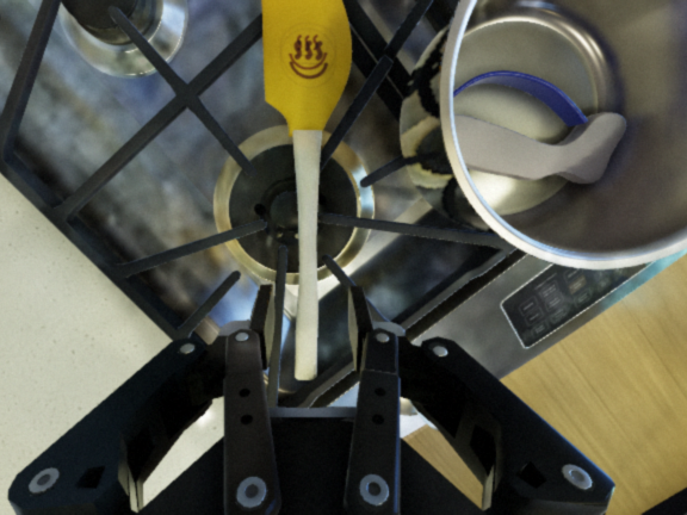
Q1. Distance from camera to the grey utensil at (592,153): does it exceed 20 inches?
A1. No.

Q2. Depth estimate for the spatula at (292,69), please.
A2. 9.1 inches.

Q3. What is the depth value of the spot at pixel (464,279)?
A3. 11.3 inches.

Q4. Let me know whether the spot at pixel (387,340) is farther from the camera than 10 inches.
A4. No.

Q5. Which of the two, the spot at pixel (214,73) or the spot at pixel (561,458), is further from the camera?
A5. The spot at pixel (214,73).

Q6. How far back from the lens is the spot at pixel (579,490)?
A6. 3.1 inches.

